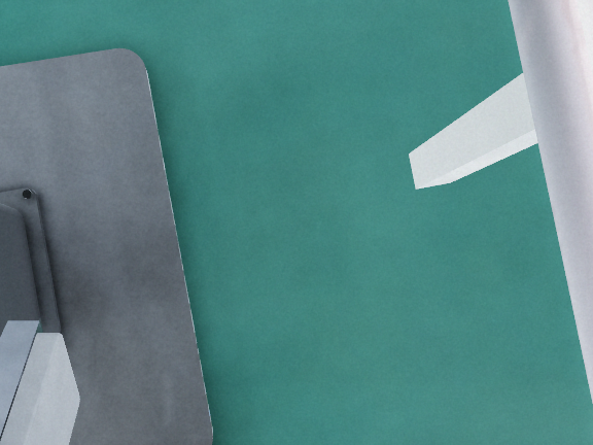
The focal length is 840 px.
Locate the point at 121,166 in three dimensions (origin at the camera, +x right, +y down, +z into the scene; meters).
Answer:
(-0.200, -0.064, 0.975)

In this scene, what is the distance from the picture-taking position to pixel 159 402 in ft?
3.141

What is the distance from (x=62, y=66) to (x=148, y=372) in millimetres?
364

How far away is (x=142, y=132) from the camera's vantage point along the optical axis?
0.980 metres

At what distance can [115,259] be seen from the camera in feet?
3.169

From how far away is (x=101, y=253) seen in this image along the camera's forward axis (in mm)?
965

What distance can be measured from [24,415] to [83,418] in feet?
2.940

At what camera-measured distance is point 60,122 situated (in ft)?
3.191

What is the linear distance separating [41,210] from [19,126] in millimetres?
100

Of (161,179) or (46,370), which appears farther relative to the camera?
(161,179)

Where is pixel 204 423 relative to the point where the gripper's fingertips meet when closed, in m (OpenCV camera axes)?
(-0.112, 0.209, 0.847)

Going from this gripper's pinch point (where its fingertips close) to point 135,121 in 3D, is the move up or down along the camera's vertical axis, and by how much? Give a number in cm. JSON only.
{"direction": "up", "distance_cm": 13.6}

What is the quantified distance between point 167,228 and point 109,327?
0.129m

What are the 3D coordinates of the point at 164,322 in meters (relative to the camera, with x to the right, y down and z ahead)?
(-0.150, 0.114, 0.965)

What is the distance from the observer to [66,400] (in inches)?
4.38

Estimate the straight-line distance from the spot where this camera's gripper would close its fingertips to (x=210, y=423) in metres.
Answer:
0.879

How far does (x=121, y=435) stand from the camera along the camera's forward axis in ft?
3.119

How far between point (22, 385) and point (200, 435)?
0.887 metres

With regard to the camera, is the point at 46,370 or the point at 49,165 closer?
the point at 46,370

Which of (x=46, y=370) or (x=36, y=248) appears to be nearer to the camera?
(x=46, y=370)

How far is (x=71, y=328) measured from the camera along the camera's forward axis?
0.955m

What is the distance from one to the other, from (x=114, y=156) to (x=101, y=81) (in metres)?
0.088

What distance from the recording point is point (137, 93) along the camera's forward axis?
0.983 metres

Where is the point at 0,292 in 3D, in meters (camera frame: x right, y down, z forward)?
(-0.275, 0.065, 0.791)
